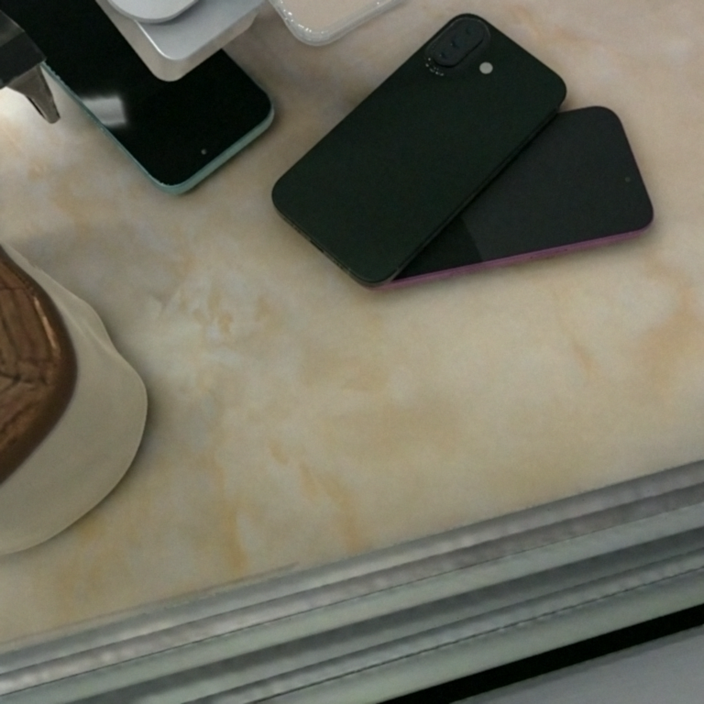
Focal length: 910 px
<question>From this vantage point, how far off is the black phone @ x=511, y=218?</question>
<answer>Roughly 426 mm from the viewpoint.</answer>
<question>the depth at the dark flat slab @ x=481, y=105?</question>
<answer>436 mm, roughly.</answer>
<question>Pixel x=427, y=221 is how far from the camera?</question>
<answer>I'd say 415 mm.</answer>
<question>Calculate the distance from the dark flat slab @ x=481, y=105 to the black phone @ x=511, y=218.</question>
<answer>Roughly 58 mm.</answer>
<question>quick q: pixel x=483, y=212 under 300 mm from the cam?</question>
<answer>no</answer>
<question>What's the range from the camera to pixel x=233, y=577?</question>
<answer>Maybe 390 mm.</answer>
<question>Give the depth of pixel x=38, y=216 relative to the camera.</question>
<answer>Approximately 428 mm.</answer>
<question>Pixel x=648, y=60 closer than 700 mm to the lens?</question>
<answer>yes</answer>
